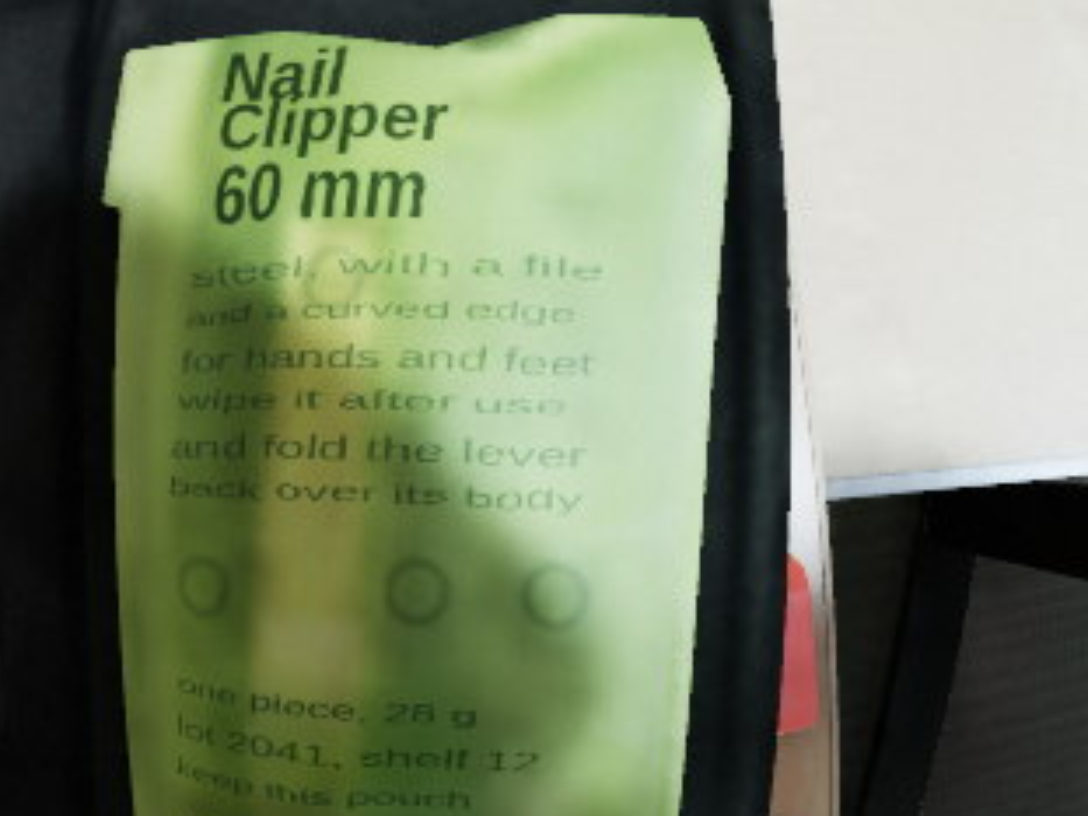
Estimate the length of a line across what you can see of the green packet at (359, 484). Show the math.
Physical size ≈ 5.7 cm
Endpoints: (115, 467), (702, 509)
Size in pixels = √((702 - 115)² + (509 - 467)²) = 589 px
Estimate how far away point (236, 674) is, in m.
0.084
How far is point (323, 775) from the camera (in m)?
0.081
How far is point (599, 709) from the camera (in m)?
0.081
